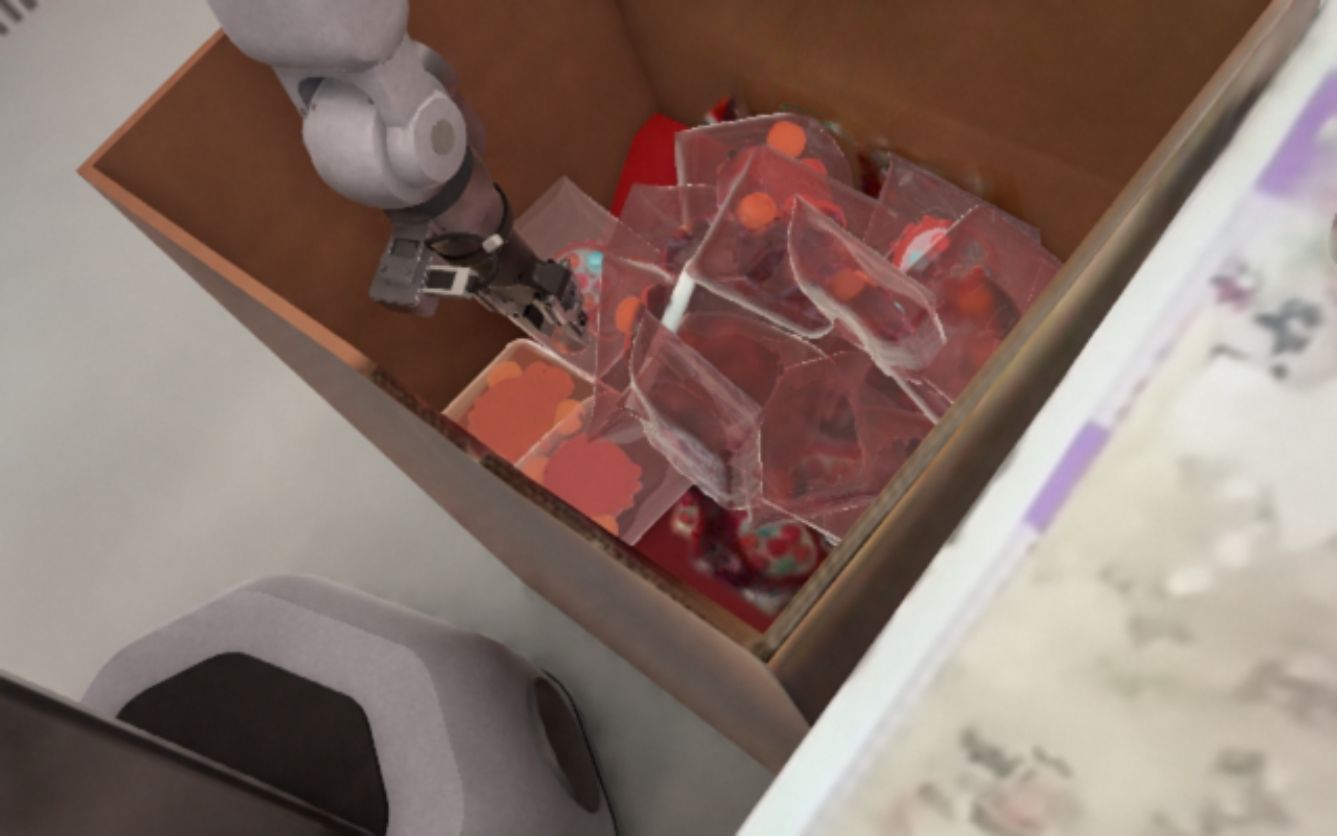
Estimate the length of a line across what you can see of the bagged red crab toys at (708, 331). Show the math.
Physical span ≈ 20.5 cm
Opposite edges: (599, 287), (824, 378)
Apparent span = √((824 - 599)² + (378 - 287)²) = 243 px
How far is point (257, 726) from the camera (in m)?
1.00
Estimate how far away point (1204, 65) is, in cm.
61.4
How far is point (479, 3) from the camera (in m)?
0.87
